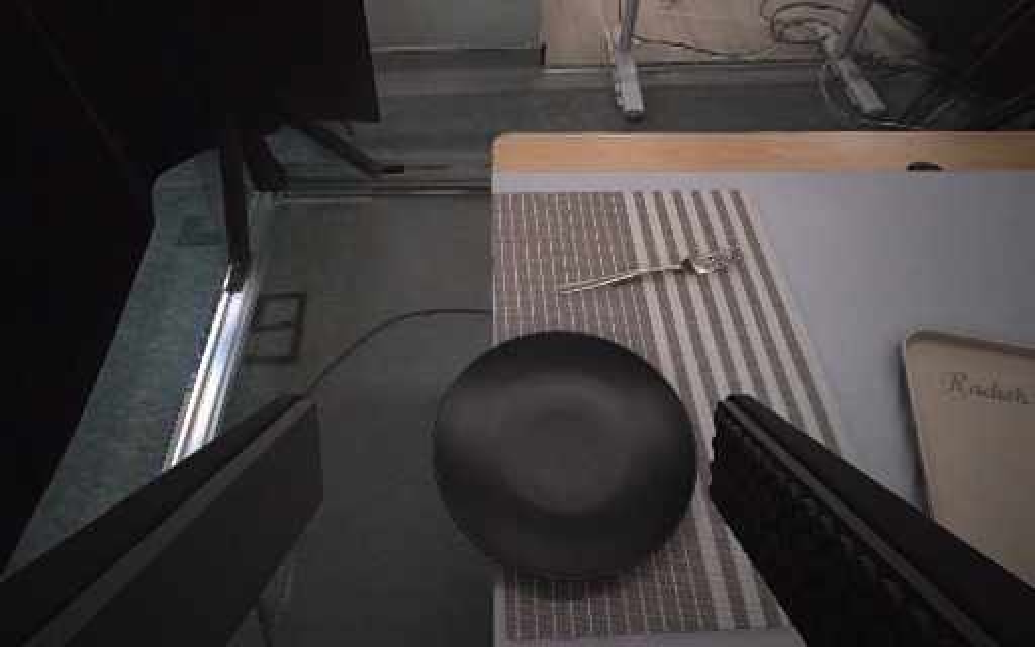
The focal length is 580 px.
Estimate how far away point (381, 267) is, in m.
1.389
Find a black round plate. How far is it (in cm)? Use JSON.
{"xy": [510, 433], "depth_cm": 47.2}
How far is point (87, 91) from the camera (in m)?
1.142
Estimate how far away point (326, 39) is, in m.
1.121
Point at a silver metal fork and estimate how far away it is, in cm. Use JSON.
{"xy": [688, 263], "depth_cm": 59.0}
